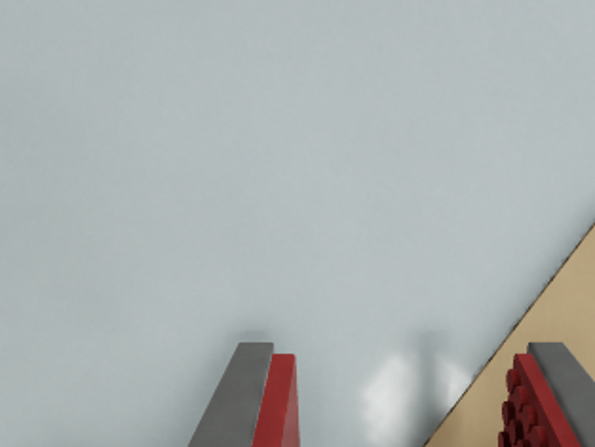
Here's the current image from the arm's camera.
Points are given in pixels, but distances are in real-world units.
<question>Say how far the spot at x=400, y=4 is from the spot at x=265, y=71. Roughly is fine. Reply in plain English.</question>
<answer>Roughly 4 cm.</answer>
<question>Report the depth value at the spot at x=113, y=160. Roughly is fine. Reply in plain English.</question>
<answer>Depth: 14 cm.</answer>
<question>Camera distance of the spot at x=265, y=71? Roughly is fine. Reply in plain English.</question>
<answer>The spot at x=265, y=71 sits about 14 cm away.</answer>
<question>depth of the spot at x=400, y=4
Roughly is fine. Reply in plain English.</question>
<answer>The depth is 14 cm.</answer>
<question>Please report the distance between the lens and the spot at x=430, y=153. Roughly is fine. Reply in plain English.</question>
<answer>Maybe 13 cm.</answer>
<question>Looking at this photo, what's the depth of the spot at x=170, y=156? Roughly is fine. Reply in plain English.</question>
<answer>Around 14 cm.</answer>
